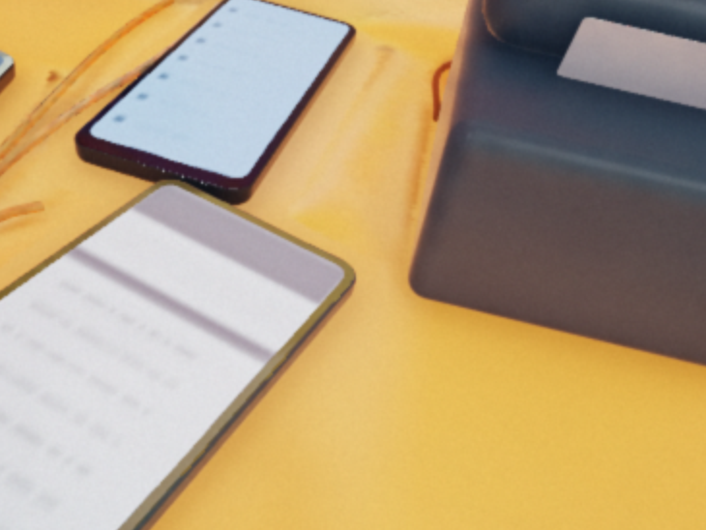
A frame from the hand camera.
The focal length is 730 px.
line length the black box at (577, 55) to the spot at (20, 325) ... 189 millimetres
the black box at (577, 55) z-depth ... 234 millimetres
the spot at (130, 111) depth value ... 304 millimetres
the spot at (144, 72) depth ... 329 millimetres
